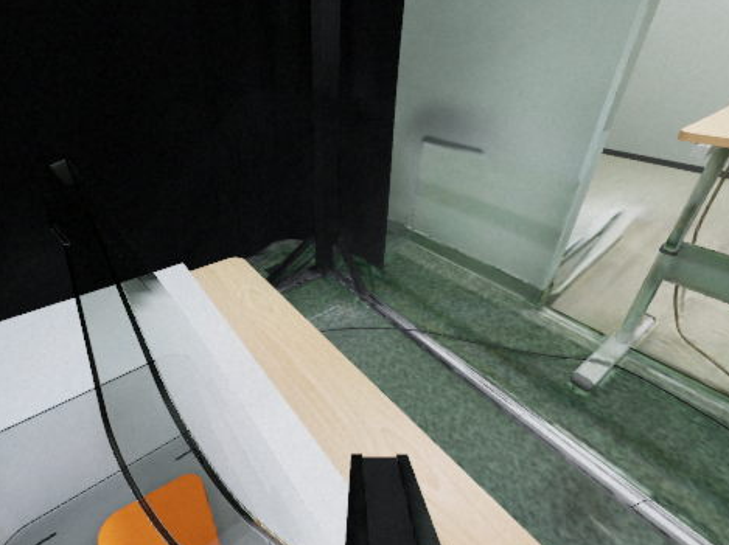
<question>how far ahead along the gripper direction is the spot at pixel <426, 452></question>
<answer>19.7 centimetres.</answer>
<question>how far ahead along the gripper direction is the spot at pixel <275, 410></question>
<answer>21.9 centimetres.</answer>
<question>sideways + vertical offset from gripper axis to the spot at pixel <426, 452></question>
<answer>Right 6.8 centimetres, down 12.7 centimetres.</answer>
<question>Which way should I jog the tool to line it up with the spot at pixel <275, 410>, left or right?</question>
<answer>Left.</answer>
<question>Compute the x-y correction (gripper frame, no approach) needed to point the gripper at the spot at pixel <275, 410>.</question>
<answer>Left 8.2 centimetres, down 9.7 centimetres.</answer>
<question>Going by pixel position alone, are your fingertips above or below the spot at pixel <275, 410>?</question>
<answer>Below.</answer>
